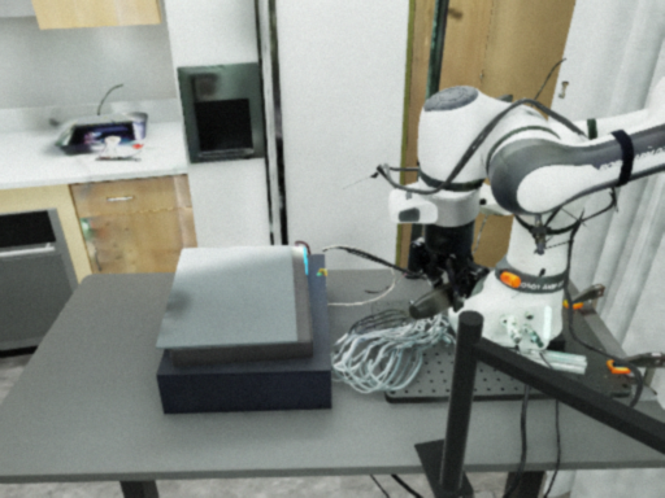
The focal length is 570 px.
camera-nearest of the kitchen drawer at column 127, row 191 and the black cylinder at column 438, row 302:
The black cylinder
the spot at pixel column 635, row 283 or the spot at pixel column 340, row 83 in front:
The spot at pixel column 635, row 283
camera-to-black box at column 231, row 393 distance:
3.3 ft
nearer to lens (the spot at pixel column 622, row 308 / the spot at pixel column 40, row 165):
The spot at pixel column 622, row 308
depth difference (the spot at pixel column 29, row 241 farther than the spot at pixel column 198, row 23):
1.2 ft
